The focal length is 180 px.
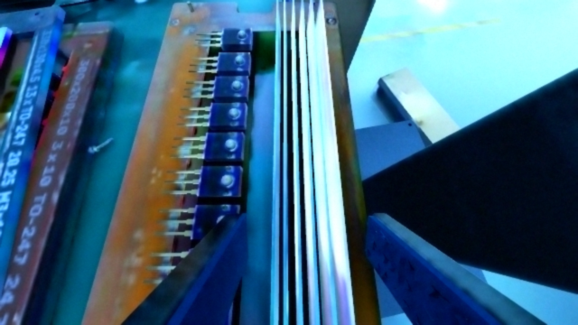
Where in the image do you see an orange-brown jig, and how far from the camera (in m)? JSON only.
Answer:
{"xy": [169, 85], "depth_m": 0.118}

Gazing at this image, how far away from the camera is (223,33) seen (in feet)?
0.411

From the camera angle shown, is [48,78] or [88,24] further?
[88,24]

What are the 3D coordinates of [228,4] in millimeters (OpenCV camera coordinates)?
(-49, -127, 143)

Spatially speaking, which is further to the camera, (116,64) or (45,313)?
(116,64)

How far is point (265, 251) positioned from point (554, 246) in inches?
7.77

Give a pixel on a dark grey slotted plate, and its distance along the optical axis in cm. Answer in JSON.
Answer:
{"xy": [49, 23], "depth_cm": 15.2}

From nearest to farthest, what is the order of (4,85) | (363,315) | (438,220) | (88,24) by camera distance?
1. (363,315)
2. (4,85)
3. (88,24)
4. (438,220)

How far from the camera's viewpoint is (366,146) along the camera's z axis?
2.092 ft

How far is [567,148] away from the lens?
108 mm

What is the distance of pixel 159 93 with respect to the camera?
4.56 inches

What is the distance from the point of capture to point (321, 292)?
81 mm

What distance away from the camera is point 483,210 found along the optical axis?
161 mm

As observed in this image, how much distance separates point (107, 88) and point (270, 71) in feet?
0.459

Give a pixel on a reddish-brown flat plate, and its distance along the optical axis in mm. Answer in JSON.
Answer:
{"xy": [27, 294], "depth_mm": 95}

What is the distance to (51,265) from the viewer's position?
10.2 cm

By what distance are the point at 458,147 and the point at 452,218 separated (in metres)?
0.078

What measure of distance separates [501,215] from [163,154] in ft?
0.854

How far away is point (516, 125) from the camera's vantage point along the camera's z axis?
12.9 cm

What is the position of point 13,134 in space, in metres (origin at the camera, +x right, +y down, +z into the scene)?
(-0.186, -0.019, 0.120)

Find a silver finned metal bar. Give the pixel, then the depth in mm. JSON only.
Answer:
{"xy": [271, 147], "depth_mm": 104}
